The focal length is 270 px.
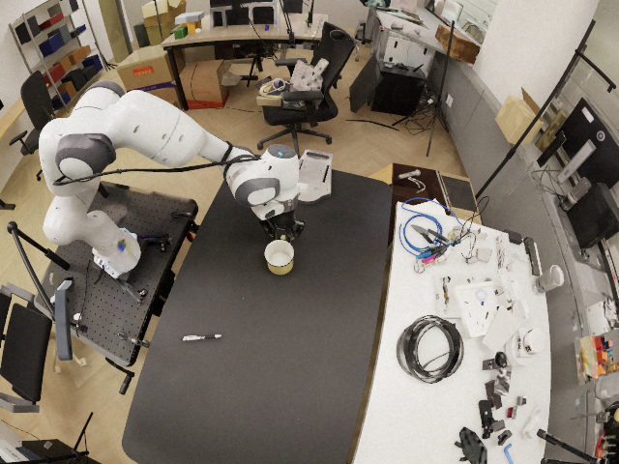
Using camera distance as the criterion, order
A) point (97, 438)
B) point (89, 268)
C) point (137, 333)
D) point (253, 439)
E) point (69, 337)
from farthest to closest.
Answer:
point (97, 438) > point (89, 268) > point (137, 333) > point (253, 439) > point (69, 337)

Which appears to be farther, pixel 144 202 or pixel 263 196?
pixel 144 202

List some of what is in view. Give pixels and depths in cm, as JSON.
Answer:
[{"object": "coiled black strip", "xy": [412, 362], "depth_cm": 71.3}, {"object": "yellow mug", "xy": [280, 253], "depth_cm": 92.8}]

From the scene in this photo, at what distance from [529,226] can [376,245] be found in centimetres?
115.7

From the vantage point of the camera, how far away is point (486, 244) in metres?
1.023

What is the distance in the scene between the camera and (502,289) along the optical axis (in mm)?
821

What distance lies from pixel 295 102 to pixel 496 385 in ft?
6.467

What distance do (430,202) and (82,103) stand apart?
4.023ft

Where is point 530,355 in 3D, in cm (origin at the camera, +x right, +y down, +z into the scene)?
(81.9, 45.7, 70.7)

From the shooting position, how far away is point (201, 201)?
1.932m

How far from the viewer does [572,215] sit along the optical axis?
1030 millimetres

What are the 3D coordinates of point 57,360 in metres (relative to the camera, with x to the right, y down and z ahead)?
(-1.809, 0.920, 1.209)

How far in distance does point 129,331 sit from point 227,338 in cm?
36.2

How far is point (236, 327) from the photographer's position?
2.622 feet

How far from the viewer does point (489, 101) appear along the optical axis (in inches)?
65.09

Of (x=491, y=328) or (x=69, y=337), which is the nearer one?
(x=69, y=337)

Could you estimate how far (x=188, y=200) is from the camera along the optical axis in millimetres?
1044

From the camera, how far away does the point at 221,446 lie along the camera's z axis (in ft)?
1.978
